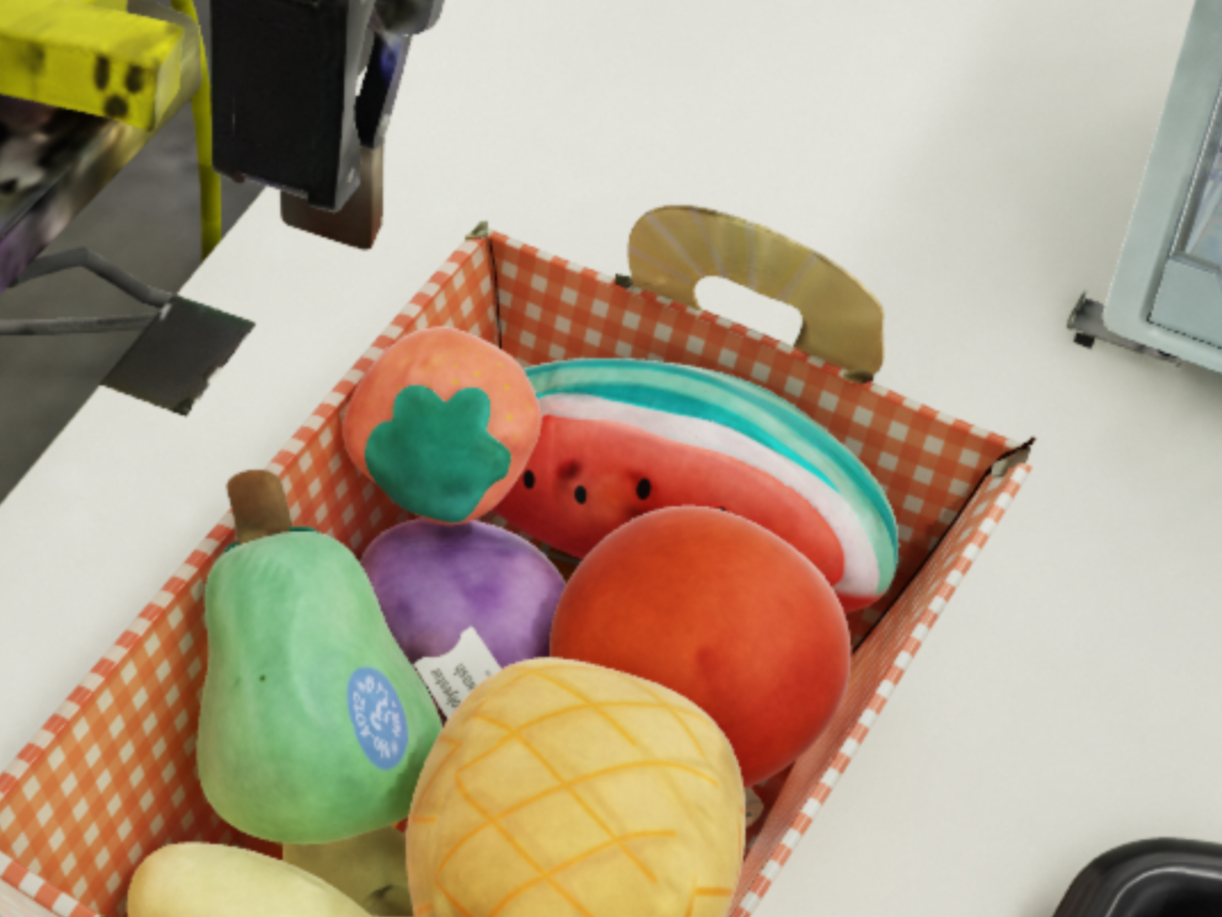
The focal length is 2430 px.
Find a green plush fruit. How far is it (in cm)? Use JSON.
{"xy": [302, 628], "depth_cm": 62.5}
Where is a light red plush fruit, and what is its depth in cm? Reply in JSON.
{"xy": [461, 409], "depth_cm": 67.0}
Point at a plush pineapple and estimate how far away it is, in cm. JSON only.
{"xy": [548, 915], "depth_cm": 55.3}
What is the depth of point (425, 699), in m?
0.643
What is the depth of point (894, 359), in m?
0.839
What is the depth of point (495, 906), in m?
0.557
